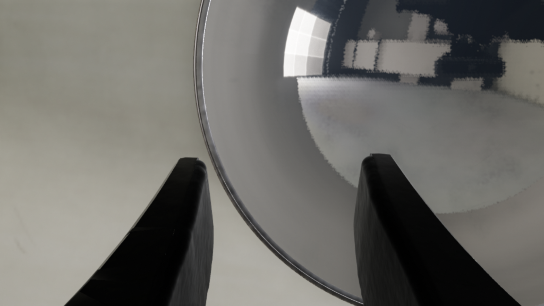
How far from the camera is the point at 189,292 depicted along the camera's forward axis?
79mm

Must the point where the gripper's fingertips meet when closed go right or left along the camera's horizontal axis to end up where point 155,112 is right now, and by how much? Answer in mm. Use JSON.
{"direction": "left", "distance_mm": 54}

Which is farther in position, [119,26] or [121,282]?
[119,26]

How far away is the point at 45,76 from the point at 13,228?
0.246 ft

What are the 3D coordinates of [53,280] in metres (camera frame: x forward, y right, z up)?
(0.238, -0.104, -0.061)

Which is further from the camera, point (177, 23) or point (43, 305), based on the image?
point (43, 305)

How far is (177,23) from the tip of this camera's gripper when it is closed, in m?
0.128

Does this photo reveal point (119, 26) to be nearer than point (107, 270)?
No

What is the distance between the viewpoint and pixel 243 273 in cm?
22.4

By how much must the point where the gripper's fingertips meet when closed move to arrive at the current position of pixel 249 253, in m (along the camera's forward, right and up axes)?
(0.118, -0.013, -0.036)

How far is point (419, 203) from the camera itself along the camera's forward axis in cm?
8.3

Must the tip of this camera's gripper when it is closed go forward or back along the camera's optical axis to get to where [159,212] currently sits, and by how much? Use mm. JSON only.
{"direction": "back", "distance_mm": 22}

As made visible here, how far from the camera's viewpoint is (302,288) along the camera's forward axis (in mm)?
221

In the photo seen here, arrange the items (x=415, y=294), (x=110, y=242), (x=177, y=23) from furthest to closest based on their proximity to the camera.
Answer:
(x=110, y=242) → (x=177, y=23) → (x=415, y=294)

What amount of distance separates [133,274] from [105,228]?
0.562ft

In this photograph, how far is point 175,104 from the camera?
8.41 inches

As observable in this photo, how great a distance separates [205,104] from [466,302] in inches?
3.68

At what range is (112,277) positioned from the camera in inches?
2.68

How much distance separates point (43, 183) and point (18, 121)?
3.0 cm

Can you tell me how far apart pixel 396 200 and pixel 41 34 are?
0.189m

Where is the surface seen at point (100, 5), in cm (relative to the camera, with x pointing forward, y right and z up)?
(21.0, -7.3, 6.2)

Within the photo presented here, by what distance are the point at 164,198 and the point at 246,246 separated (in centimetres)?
14.1

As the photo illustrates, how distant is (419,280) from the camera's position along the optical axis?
0.068 metres

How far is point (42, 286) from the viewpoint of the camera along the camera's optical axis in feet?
0.784

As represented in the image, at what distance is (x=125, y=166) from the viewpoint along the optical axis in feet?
0.728

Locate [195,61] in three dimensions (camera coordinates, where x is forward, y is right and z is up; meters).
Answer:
(0.138, -0.021, 0.025)

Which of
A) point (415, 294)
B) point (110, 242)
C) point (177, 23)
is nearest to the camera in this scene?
point (415, 294)
